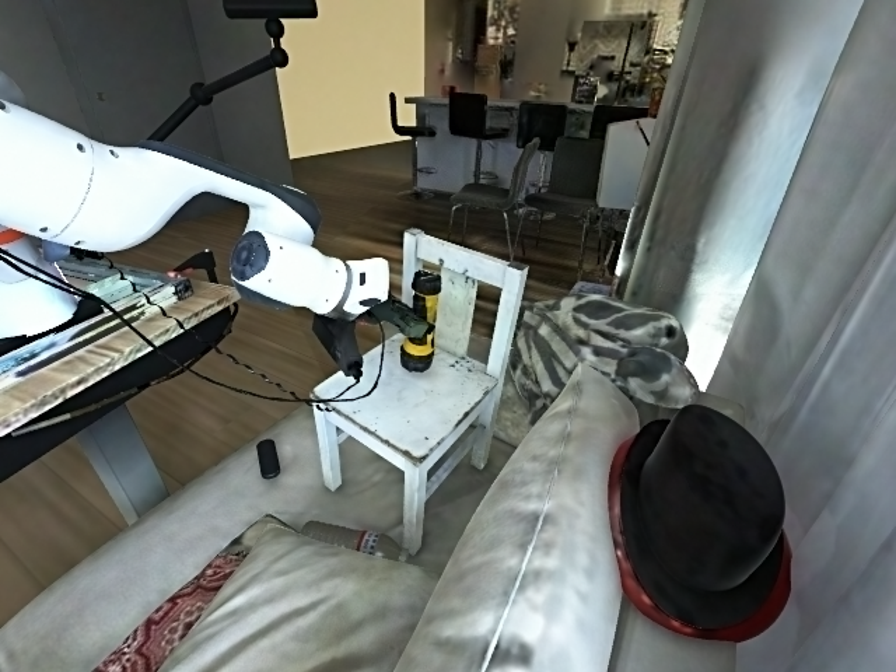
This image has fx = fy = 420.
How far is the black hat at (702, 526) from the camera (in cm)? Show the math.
Actual size ≈ 22.7 cm
Endpoints: (702, 406), (702, 628)
Apparent size = 628 - 406 = 222 px
Distance from the camera = focal length · actual size / apparent size = 420 · 22.7 / 222 = 42.9 cm
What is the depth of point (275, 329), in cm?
224.3
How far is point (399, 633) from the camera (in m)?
0.543
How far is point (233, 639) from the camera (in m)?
0.513
